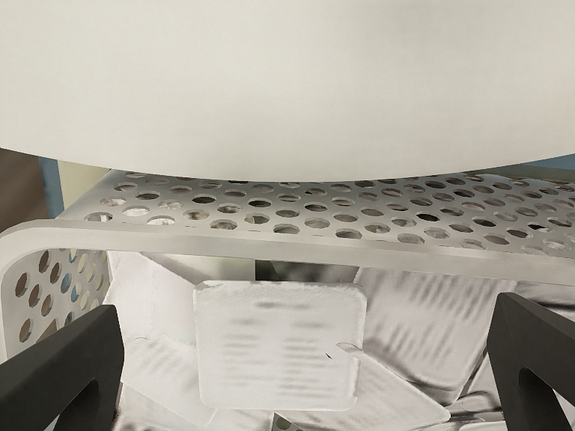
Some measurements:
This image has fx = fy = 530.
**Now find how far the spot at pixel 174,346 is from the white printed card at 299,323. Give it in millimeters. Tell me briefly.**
Somewhere around 60mm.

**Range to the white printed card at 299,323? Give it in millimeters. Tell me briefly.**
Somewhere near 202mm.

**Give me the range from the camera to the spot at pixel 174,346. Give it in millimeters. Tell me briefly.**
227mm.

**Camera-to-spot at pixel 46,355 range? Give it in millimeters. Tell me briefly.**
79mm, roughly.

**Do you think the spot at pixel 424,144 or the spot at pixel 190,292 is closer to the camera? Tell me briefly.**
The spot at pixel 424,144 is the nearer one.

